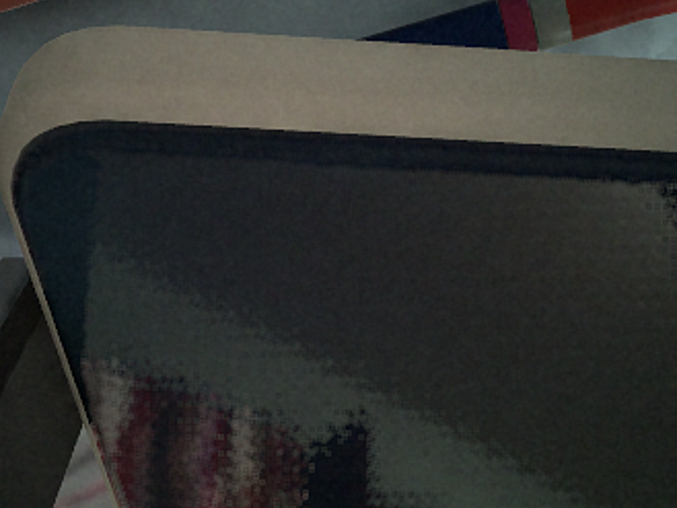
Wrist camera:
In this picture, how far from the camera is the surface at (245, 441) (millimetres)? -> 93
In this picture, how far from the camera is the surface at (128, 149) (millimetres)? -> 61
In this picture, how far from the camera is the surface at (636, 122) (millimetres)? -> 65
